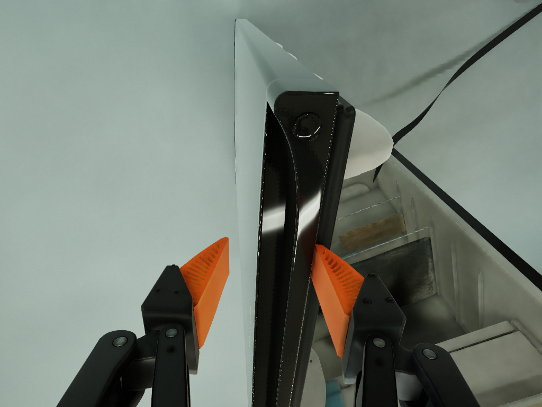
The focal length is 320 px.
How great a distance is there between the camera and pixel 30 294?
1231 mm

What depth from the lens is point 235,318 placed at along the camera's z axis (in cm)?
144.2

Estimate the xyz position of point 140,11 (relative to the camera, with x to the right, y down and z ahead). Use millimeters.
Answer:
(-323, -474, 801)

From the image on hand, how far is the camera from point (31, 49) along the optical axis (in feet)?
2.672

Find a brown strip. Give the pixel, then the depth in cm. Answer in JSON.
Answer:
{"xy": [361, 233], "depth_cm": 92.9}

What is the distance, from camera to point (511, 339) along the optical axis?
503mm

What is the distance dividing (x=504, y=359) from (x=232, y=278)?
97.1cm

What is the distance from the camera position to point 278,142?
175mm

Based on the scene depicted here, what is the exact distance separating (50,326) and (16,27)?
1.120 m

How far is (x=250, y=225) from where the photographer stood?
0.967 ft

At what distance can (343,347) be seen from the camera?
0.468ft

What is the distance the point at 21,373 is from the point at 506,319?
1872 millimetres

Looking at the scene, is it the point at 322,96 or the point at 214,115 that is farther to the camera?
the point at 214,115

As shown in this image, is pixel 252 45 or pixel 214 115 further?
pixel 214 115

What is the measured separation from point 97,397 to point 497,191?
4.811 feet

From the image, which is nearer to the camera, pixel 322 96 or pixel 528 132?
pixel 322 96

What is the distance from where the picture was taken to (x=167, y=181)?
1.051 m

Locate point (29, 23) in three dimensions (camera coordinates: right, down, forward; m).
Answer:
(-0.587, -0.438, 0.786)
